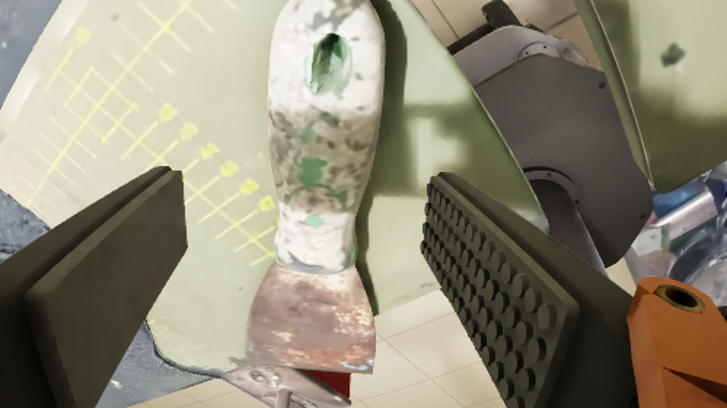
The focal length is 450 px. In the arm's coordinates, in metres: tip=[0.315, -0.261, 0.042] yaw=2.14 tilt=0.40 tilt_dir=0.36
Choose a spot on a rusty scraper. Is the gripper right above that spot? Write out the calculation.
Rusty scraper: pixel (318, 70)
Where the gripper would land: (310, 162)
Gap right in the picture ≈ 0.001 m
Gap up in the picture ≈ 0.027 m
Picture right, in the arm's axes = (cos(yaw), sin(yaw)) = (cos(2.14), sin(2.14)) = (-0.539, 0.842)
Picture up, in the arm's axes = (-sin(yaw), cos(yaw)) = (-0.842, -0.539)
Move = gap right × picture right + gap up × picture up = 0.001 × (-0.539, 0.842) + 0.027 × (-0.842, -0.539) = (-0.023, -0.014) m
Goal = tip + move = (0.315, -0.261) + (-0.023, -0.014) = (0.292, -0.275) m
Distance to move = √((-0.023)² + (-0.014)²) = 0.027 m
Lined up (within 0.02 m)? 0.027 ≥ 0.02, so no
